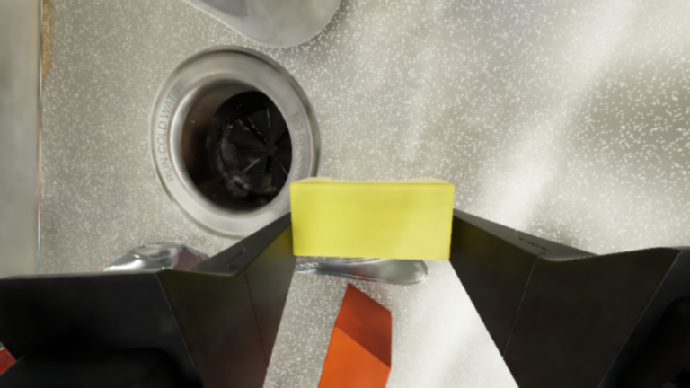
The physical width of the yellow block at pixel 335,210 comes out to 2.9 cm.
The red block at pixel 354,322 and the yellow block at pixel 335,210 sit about 7.1 cm from each other.
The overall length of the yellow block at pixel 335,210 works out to 5.9 cm.
